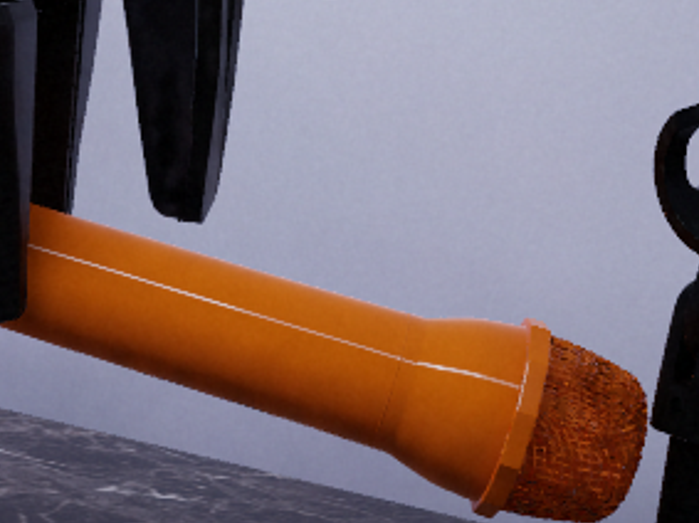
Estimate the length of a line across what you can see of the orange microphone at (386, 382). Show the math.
Real size ≈ 15.3 cm
Edge pixels: (27, 280), (642, 455)
Size in the image = √((642 - 27)² + (455 - 280)²) = 639 px
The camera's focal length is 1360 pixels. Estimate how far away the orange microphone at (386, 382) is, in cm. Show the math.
Depth = focal length · real size / size in the image = 1360 · 15.3 / 639 = 32.6 cm
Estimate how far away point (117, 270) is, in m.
0.330
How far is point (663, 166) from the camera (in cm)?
33.1
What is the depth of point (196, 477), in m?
0.713
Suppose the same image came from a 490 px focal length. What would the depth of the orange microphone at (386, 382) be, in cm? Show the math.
Depth = focal length · real size / size in the image = 490 · 15.3 / 639 = 11.7 cm
